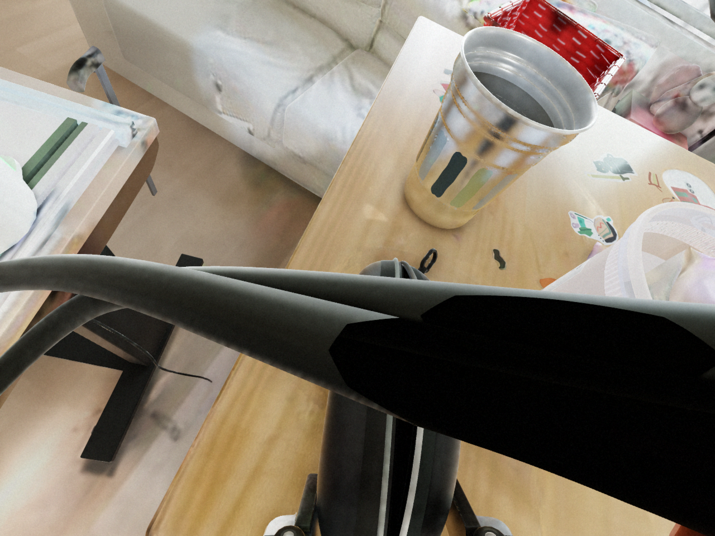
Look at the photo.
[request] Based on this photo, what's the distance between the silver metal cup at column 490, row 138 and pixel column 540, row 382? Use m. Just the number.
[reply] 0.21
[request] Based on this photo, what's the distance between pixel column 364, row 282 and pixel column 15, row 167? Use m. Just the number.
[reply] 0.62
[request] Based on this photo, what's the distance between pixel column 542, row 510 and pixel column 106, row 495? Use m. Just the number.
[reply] 1.09
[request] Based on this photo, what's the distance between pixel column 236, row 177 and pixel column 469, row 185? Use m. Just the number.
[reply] 1.32
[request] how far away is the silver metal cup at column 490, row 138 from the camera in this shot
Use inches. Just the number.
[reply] 8
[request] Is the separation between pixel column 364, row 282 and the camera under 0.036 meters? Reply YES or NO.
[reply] YES.
